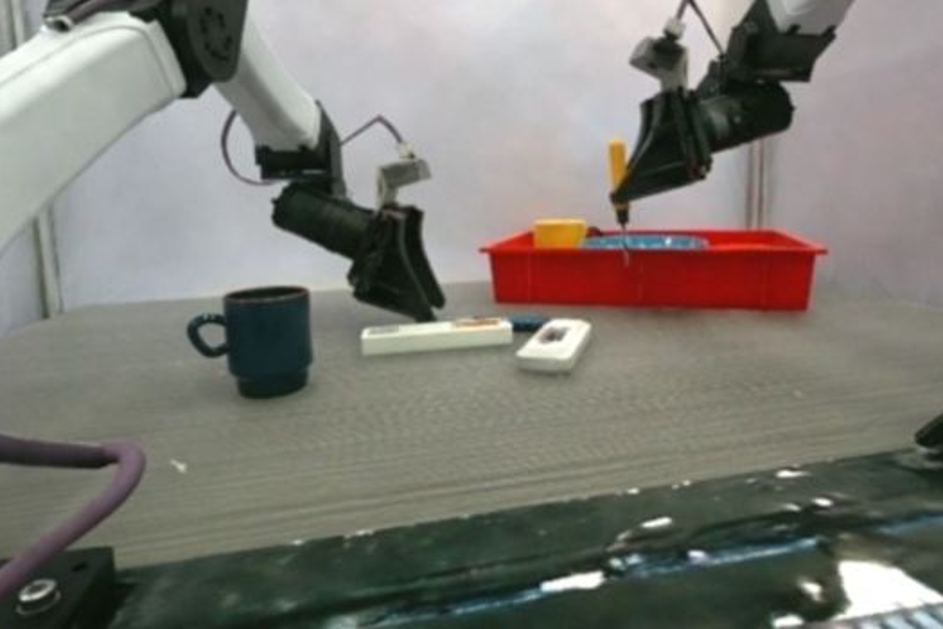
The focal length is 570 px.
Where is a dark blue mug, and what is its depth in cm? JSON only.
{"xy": [268, 326], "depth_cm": 43.6}
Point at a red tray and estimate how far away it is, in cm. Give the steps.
Pixel: (785, 270)
Endpoints: (490, 271), (813, 271)
Size in pixels = 813 − 490 = 323 px
Physical size ≈ 40.7 cm
Distance from the camera = focal length × physical size ÷ size in pixels = 570 × 40.7 ÷ 323 = 71.8 cm
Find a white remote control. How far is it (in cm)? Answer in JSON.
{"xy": [554, 356], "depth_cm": 48.7}
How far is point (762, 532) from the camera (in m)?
0.263
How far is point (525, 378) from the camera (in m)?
0.486
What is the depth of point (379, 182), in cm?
60.6
